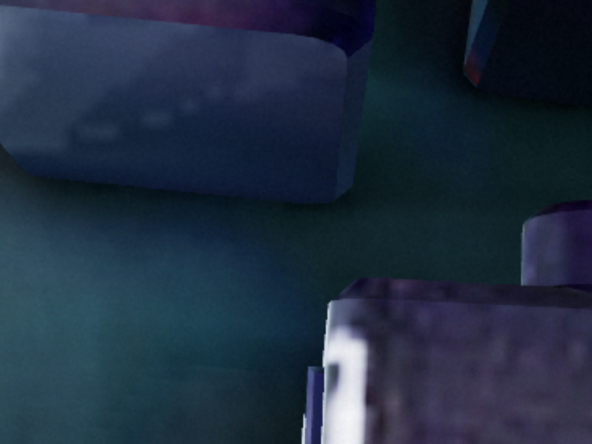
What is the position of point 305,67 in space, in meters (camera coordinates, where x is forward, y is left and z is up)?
(0.126, -0.001, 0.015)

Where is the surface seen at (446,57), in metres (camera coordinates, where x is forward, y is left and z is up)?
(0.191, -0.022, 0.024)

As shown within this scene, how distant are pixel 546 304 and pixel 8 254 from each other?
0.098m

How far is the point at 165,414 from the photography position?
0.180m

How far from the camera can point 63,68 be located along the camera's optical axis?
0.134 m

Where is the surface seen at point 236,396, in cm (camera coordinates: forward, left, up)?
(18.1, 0.8, -2.4)

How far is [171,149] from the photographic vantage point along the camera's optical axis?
0.530 feet

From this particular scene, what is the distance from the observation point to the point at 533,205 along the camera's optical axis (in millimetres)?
186

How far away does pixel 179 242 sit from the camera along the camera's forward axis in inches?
7.30

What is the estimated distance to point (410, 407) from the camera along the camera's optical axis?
4.25 inches

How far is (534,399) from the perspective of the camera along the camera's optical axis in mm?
108

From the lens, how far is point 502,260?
0.605ft

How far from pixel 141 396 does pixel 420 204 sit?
0.048 metres

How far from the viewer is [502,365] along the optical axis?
0.109 meters
